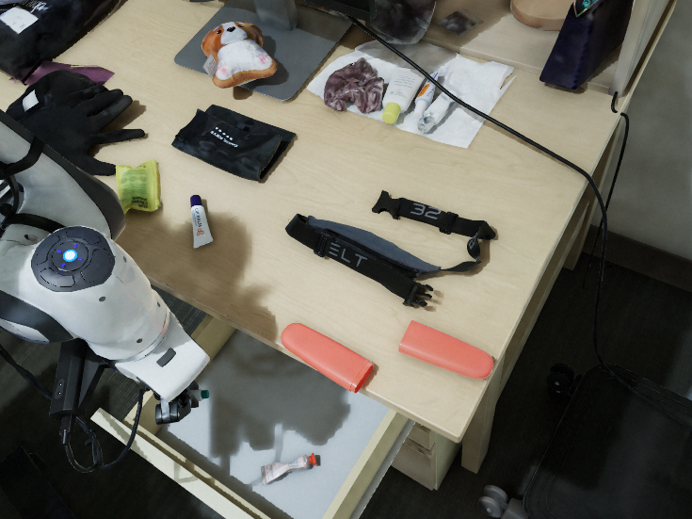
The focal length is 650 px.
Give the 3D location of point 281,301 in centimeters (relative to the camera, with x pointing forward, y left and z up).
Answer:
(84.1, 8.4, -5.5)

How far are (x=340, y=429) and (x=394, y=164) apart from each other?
39.8cm

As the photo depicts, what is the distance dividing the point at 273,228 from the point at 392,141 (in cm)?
22.1

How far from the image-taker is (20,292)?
0.61 metres

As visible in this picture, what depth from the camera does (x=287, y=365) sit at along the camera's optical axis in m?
1.02

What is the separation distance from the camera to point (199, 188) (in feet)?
3.15

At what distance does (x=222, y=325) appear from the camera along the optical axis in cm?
102.7

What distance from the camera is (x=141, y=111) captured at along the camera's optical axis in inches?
41.96

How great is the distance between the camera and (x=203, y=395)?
0.87 m

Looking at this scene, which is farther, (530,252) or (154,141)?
(154,141)

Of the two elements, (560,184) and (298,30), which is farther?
(298,30)

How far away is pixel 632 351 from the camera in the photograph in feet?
5.00

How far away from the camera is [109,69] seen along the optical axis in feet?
3.72

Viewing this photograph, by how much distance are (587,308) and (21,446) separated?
1403mm

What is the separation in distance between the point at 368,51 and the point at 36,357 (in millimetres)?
1252

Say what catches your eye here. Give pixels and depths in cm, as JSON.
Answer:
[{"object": "black strap", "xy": [330, 238], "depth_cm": 86.8}, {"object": "dark blue pouch", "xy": [583, 50], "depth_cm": 89.9}, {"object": "purple scrunchie", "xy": [369, 95], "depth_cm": 98.7}, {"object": "red case", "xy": [348, 376], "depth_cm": 75.3}, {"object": "black pouch", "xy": [256, 141], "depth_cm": 96.6}]

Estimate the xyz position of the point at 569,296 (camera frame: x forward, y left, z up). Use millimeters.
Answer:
(1621, -559, -92)

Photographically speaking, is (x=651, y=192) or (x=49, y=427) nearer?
(x=651, y=192)
